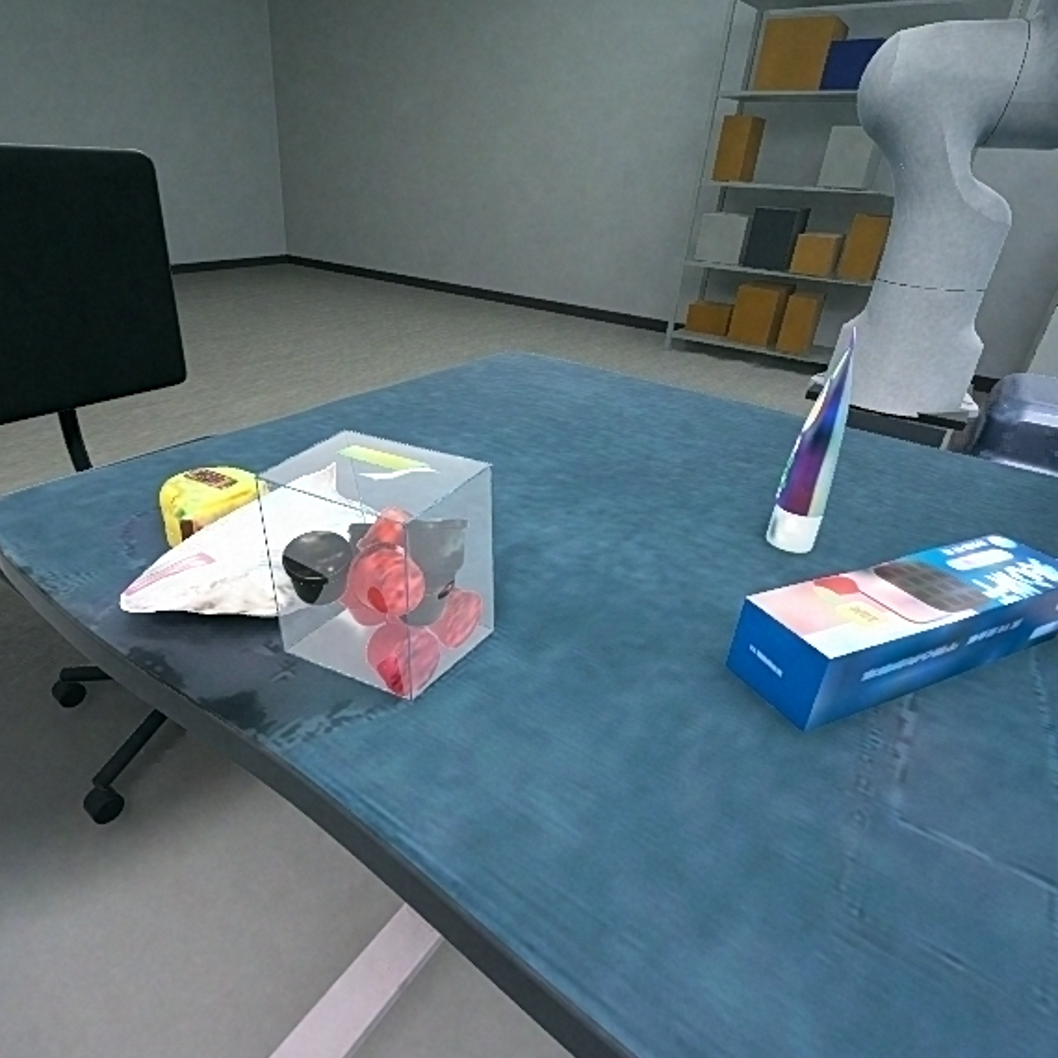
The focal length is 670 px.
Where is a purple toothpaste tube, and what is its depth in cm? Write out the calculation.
Position in the image: (830, 418)
Endpoints: (796, 514), (855, 336)
Size in pixels = sqrt((855 - 796)^2 + (514 - 336)^2) = 188 px
Physical size ≈ 12.7 cm
Distance from the camera = focal length * physical size / size in pixels = 670 * 12.7 / 188 = 45.3 cm
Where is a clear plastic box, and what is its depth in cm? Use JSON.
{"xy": [355, 520], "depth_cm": 29.4}
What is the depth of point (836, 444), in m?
0.451
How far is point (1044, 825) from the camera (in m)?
0.293
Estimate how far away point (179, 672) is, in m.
0.352
